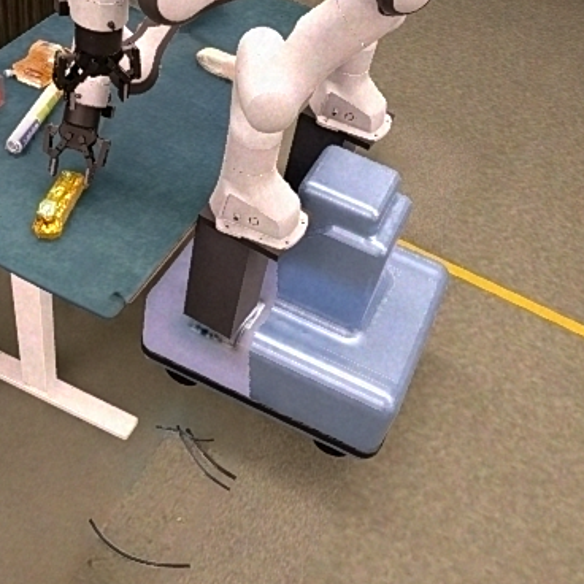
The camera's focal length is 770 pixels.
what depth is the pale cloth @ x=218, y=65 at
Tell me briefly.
Maybe 206 cm.
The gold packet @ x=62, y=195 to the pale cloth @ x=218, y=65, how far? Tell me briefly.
roughly 68 cm
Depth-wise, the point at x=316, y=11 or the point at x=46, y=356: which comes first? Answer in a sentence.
That would be the point at x=316, y=11.
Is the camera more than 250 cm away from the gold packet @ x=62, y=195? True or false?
false
